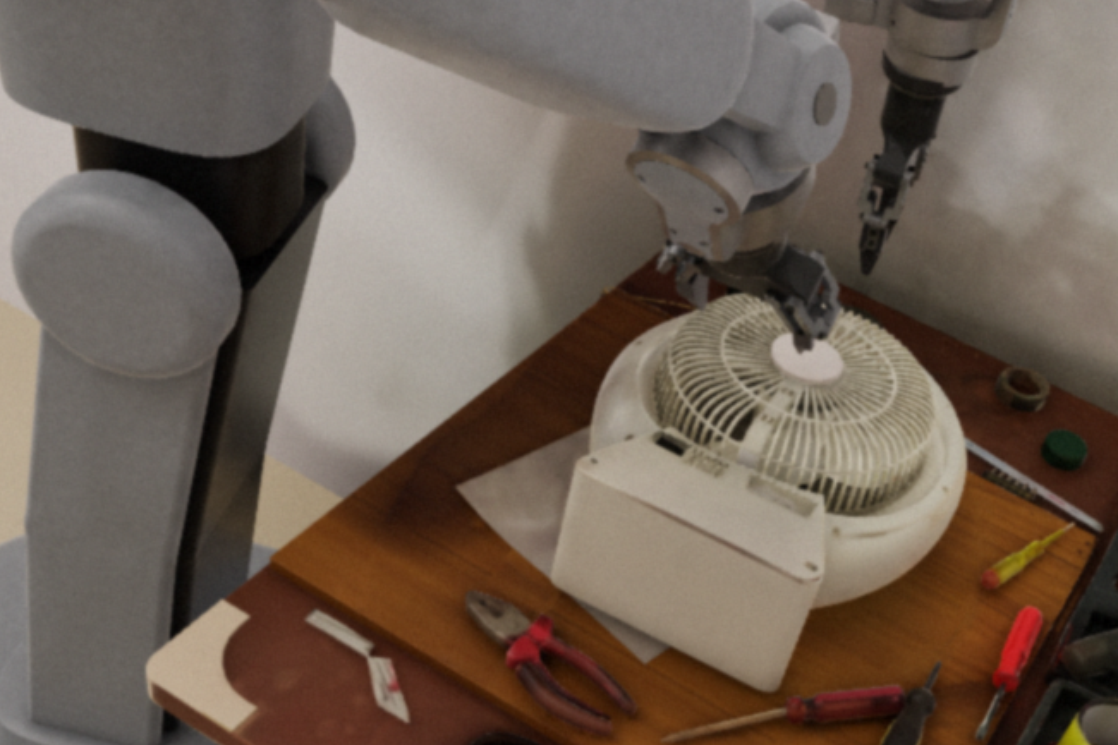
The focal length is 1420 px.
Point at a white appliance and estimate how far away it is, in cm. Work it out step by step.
Position in the image: (818, 510)
Edge pixels: (597, 396), (921, 558)
Span in pixels = √((921 - 597)² + (558 - 396)²) = 362 px
Real span ≈ 27.2 cm
Distance from the camera = focal length · real span / span in pixels = 1420 · 27.2 / 362 = 106.7 cm
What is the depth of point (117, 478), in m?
1.078
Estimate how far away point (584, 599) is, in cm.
102.5
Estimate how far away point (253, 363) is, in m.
1.080
